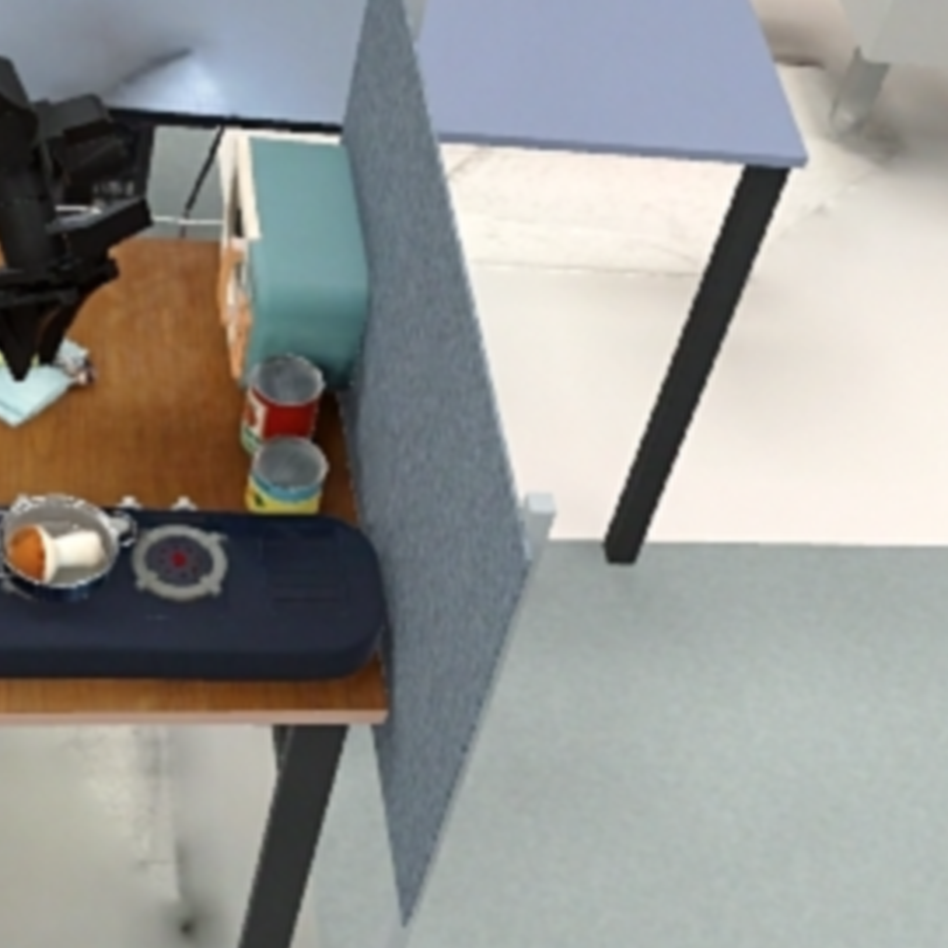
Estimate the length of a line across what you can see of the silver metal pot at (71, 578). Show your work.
True span ≈ 10.3 cm
Edge pixels: (10, 509), (104, 581)
Span in pixels = sqrt((104 - 10)^2 + (581 - 509)^2) = 118 px
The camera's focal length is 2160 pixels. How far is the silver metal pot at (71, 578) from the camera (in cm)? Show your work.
Distance = focal length * true span / span in pixels = 2160 * 10.3 / 118 = 188.5 cm
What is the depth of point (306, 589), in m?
1.87
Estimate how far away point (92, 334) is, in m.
2.07
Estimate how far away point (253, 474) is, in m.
1.94
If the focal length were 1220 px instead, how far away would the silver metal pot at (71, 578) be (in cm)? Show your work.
Distance = focal length * true span / span in pixels = 1220 * 10.3 / 118 = 106.5 cm
